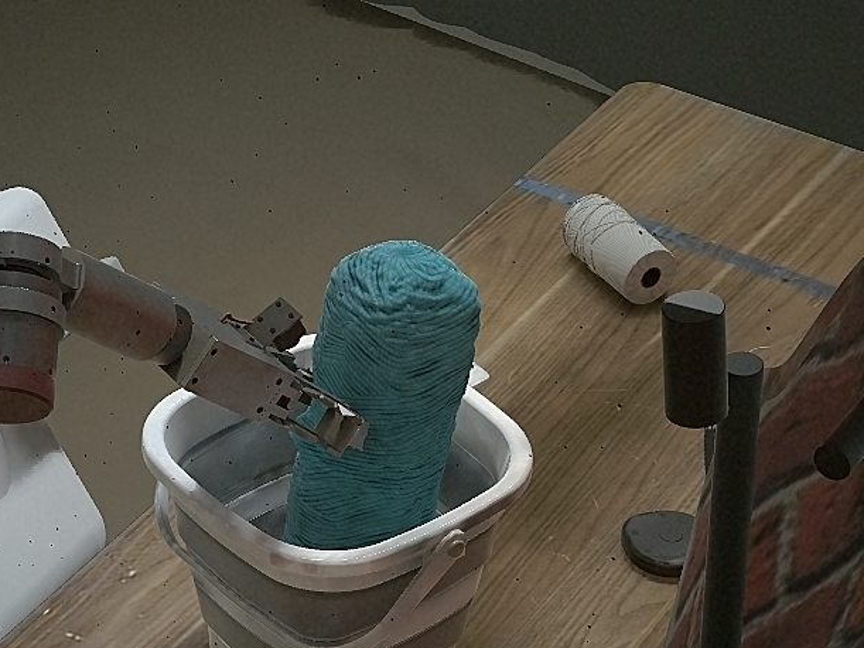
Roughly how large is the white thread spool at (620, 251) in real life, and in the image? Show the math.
True span ≈ 11.1 cm
Endpoints: (571, 206), (664, 292)
Span in pixels = sqrt((664 - 571)^2 + (292 - 206)^2) = 127 px
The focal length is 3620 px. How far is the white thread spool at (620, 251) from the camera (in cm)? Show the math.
Distance = focal length * true span / span in pixels = 3620 * 11.1 / 127 = 316.4 cm
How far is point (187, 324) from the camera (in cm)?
237.9
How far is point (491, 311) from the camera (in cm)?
303.2
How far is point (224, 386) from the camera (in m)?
2.39
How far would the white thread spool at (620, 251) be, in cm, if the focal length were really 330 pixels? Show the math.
Distance = focal length * true span / span in pixels = 330 * 11.1 / 127 = 28.8 cm
